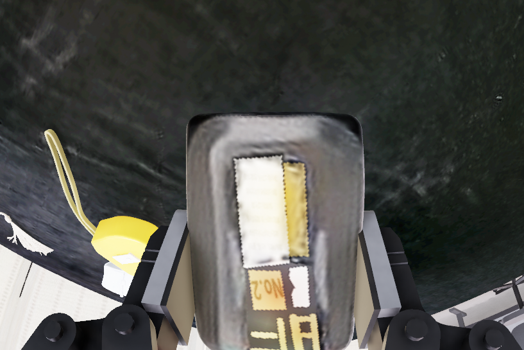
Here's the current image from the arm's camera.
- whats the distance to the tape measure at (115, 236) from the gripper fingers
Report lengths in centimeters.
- approximately 22.6 centimeters
